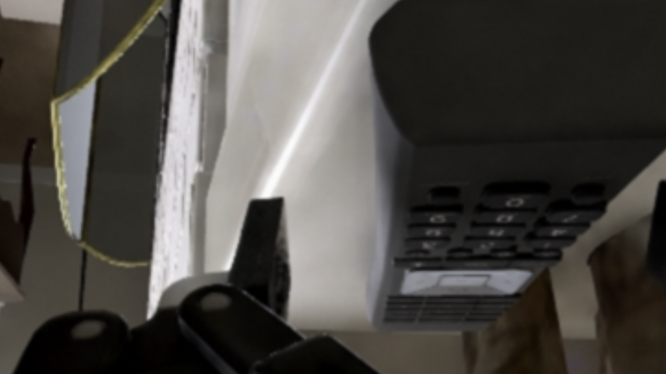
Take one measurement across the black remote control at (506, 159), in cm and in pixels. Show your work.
Real size ~ 4.7 cm
Edge pixels: (375, 159), (654, 159)
Size in the image = 654 - 375 = 279 px
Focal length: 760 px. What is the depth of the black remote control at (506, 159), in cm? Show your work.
Distance from the camera = focal length * real size / size in the image = 760 * 4.7 / 279 = 12.8 cm
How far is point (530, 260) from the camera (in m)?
0.18
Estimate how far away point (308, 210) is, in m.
0.23
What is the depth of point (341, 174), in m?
0.20
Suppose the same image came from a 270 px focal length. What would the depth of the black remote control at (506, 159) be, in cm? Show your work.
Distance from the camera = focal length * real size / size in the image = 270 * 4.7 / 279 = 4.5 cm
